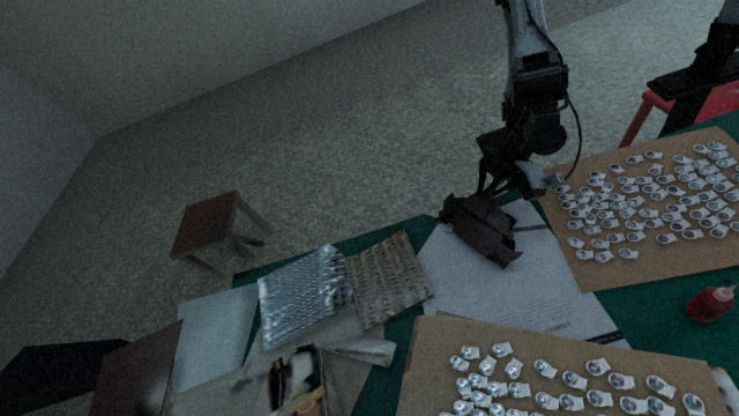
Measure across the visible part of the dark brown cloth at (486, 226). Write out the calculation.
Actual span ≈ 21.8 cm
Edges: (451, 194), (519, 257)
Apparent span = √((519 − 451)² + (257 − 194)²) = 93 px
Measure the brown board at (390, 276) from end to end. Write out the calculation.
Actual span ≈ 17.0 cm
Edges: (354, 293), (418, 263)
Apparent span = √((418 − 354)² + (293 − 263)²) = 71 px
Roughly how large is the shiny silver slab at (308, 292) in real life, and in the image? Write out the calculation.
Actual span ≈ 24.9 cm
Edges: (261, 316), (348, 273)
Apparent span = √((348 − 261)² + (316 − 273)²) = 97 px
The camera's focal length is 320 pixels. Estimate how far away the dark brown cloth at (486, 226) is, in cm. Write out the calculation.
Distance = focal length × actual span ÷ apparent span = 320 × 21.8 ÷ 93 = 75.0 cm
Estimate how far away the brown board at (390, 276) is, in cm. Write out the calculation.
Distance = focal length × actual span ÷ apparent span = 320 × 17.0 ÷ 71 = 76.6 cm
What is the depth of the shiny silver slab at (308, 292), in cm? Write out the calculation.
Distance = focal length × actual span ÷ apparent span = 320 × 24.9 ÷ 97 = 82.1 cm
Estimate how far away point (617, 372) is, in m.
0.465
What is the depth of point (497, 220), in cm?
69.0
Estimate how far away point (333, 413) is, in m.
0.597
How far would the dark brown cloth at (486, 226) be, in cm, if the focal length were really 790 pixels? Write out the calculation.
Distance = focal length × actual span ÷ apparent span = 790 × 21.8 ÷ 93 = 185.2 cm
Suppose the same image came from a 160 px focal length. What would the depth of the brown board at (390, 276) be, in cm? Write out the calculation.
Distance = focal length × actual span ÷ apparent span = 160 × 17.0 ÷ 71 = 38.3 cm
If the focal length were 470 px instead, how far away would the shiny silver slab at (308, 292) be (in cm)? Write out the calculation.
Distance = focal length × actual span ÷ apparent span = 470 × 24.9 ÷ 97 = 120.6 cm
